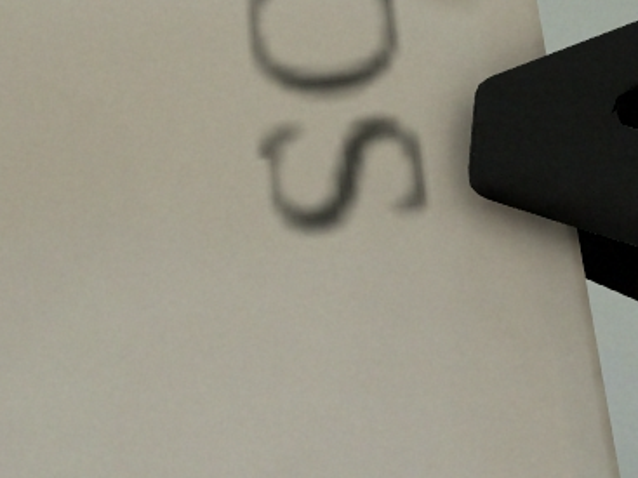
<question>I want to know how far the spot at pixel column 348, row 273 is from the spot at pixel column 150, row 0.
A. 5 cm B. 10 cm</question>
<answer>A. 5 cm</answer>
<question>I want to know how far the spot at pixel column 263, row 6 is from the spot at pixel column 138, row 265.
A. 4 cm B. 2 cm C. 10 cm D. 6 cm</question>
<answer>A. 4 cm</answer>
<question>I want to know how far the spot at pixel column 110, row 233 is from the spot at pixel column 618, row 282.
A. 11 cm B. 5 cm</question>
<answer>B. 5 cm</answer>
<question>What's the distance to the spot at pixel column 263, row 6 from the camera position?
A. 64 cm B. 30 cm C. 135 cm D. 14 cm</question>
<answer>B. 30 cm</answer>
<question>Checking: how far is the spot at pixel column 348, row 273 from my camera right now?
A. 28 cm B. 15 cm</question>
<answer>A. 28 cm</answer>
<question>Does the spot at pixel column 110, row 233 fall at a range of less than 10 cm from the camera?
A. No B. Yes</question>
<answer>A. No</answer>
